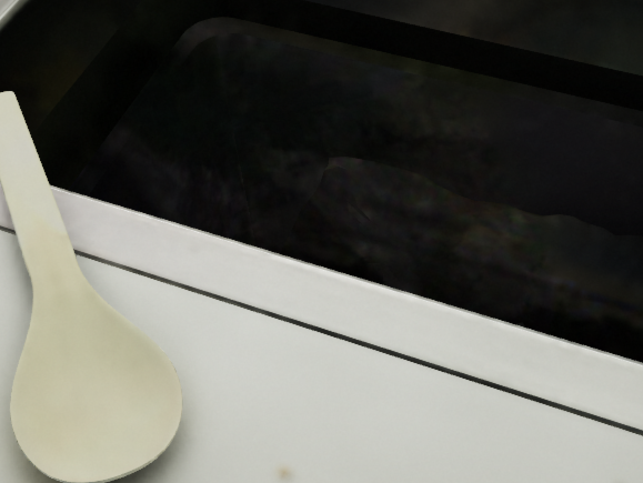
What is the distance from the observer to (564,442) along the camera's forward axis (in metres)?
0.203

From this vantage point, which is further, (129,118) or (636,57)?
(129,118)

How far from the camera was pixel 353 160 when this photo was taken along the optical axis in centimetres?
71.5

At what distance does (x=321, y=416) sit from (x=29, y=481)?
6.5cm

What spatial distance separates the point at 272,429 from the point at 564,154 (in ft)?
1.616

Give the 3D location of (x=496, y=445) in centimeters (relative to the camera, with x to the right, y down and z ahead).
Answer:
(3.8, 4.4, 20.3)

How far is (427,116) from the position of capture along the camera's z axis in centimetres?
67.5

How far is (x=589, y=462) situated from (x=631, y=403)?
0.017 meters

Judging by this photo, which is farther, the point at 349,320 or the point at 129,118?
the point at 129,118

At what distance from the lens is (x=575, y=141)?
641mm

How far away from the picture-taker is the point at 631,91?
719 mm

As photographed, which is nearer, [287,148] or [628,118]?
[628,118]

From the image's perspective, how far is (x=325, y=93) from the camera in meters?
0.697

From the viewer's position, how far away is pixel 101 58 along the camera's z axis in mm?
629

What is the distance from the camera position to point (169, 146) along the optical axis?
0.678 m

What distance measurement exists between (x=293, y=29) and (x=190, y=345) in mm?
619

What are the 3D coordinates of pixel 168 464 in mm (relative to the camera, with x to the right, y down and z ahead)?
(-33, 49, 203)
